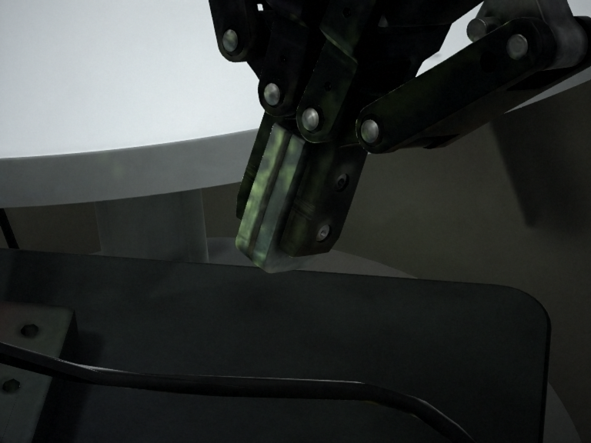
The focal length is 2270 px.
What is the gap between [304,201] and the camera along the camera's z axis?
1.824 ft

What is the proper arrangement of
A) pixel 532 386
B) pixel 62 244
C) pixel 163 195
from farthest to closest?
pixel 62 244 → pixel 163 195 → pixel 532 386

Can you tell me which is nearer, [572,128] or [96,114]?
[96,114]

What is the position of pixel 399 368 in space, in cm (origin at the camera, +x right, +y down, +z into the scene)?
(3.4, 4.8, 73.8)

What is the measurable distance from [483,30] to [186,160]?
1.159 ft

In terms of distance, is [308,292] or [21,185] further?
[21,185]

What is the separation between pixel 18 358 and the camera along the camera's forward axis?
0.643 meters

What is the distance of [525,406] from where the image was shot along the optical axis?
2.372 ft

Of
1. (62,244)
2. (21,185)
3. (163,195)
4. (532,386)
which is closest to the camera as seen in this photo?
(532,386)

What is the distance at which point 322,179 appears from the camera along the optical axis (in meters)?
0.551

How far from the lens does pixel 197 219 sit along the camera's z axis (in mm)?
1454

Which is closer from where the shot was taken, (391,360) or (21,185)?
(391,360)

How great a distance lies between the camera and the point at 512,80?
50.4cm

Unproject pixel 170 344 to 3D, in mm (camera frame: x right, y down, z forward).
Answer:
(-41, 41, 752)

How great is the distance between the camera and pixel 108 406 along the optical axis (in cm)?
73.1

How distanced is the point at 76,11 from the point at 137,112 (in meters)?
0.073

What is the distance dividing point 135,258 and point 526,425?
0.154m

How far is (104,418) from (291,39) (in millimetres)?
218

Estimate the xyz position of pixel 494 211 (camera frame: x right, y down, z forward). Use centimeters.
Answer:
(16.9, -0.8, 192.6)

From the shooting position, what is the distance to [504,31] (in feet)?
1.652

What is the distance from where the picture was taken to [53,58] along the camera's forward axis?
88.6 cm

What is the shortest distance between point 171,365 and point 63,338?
36 mm

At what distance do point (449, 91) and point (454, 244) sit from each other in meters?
1.386
